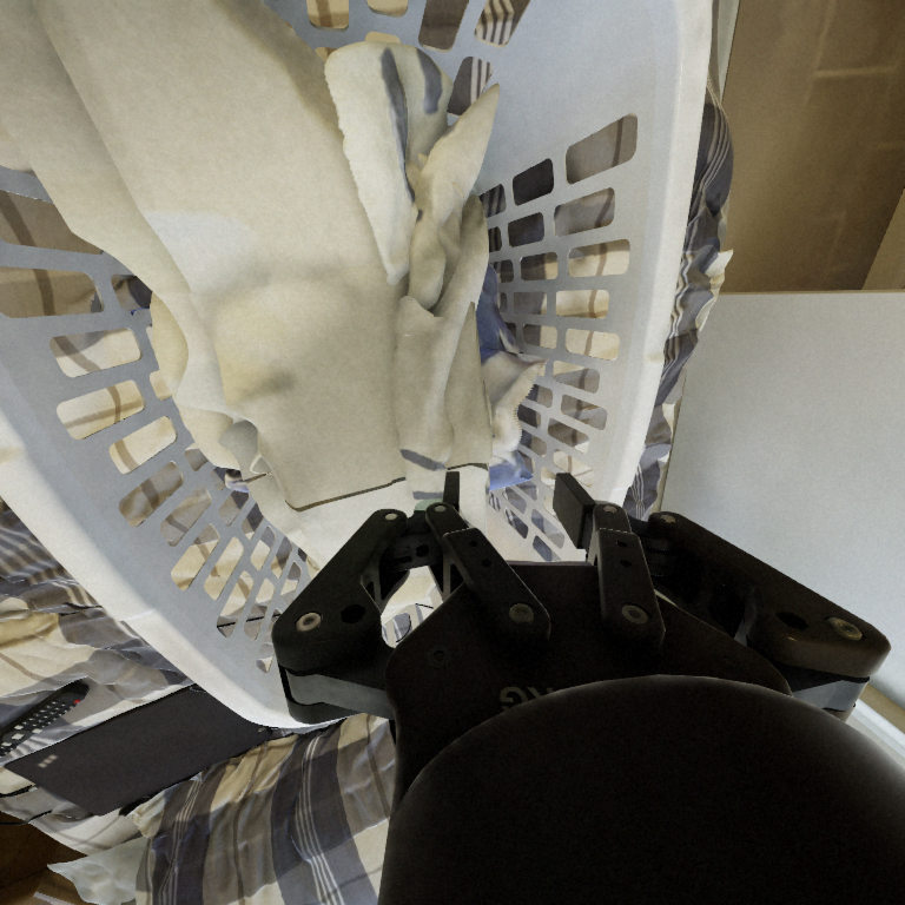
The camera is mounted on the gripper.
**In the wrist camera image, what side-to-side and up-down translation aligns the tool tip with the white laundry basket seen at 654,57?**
8.2 cm to the right, 22.3 cm up

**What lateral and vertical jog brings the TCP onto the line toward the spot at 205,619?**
23.5 cm to the left, 14.4 cm down

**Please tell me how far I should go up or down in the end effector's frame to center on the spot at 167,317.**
8.7 cm up

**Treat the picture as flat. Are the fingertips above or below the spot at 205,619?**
above

